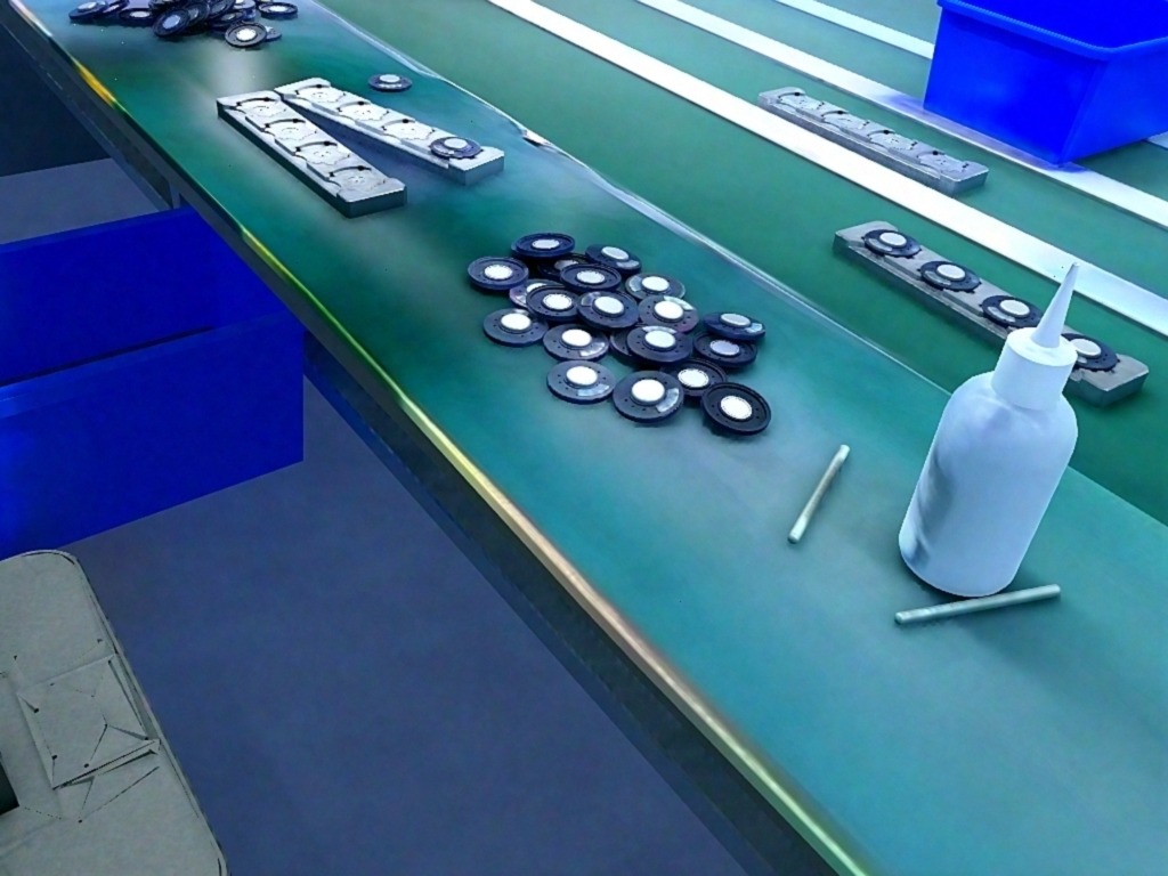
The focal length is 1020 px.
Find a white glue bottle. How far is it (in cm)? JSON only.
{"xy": [972, 517], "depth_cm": 41.9}
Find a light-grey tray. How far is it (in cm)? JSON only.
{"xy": [797, 104], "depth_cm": 90.3}
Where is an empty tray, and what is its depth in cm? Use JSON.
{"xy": [364, 187], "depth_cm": 69.9}
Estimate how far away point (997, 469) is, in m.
0.40
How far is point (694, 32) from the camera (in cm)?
109.0
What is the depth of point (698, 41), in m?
1.06
